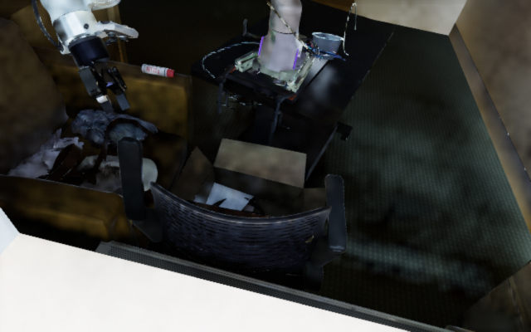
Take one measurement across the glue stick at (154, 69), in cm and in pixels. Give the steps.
Real span ≈ 13.1 cm
Endpoints: (141, 68), (175, 73)
Span in pixels = √((175 − 141)² + (73 − 68)²) = 34 px
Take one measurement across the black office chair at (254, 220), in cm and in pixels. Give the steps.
Real span ≈ 58.2 cm
Endpoints: (122, 196), (346, 238)
Span in pixels = √((346 − 122)² + (238 − 196)²) = 228 px
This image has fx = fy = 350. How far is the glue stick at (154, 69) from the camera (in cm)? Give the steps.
Depth = focal length × real span / span in pixels = 350 × 13.1 / 34 = 134.9 cm
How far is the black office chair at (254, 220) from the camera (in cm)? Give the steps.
Depth = focal length × real span / span in pixels = 350 × 58.2 / 228 = 89.3 cm
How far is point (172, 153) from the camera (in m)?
1.44
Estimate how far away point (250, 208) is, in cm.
124.2
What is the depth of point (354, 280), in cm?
161.2
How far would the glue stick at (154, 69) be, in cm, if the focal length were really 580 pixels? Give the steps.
Depth = focal length × real span / span in pixels = 580 × 13.1 / 34 = 223.5 cm
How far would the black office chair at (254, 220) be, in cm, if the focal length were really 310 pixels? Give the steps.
Depth = focal length × real span / span in pixels = 310 × 58.2 / 228 = 79.1 cm
